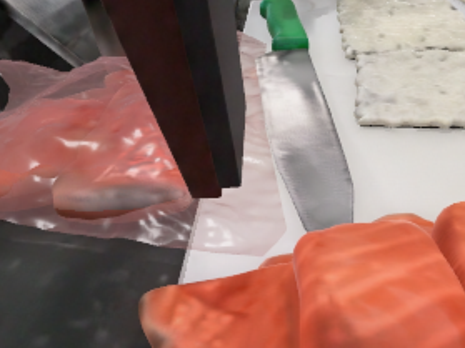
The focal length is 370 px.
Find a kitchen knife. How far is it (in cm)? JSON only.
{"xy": [299, 117], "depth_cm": 25.2}
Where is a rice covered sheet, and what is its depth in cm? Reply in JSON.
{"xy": [419, 102], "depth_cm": 24.3}
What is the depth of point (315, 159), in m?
0.219
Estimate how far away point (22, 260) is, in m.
0.200
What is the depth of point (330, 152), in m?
0.221
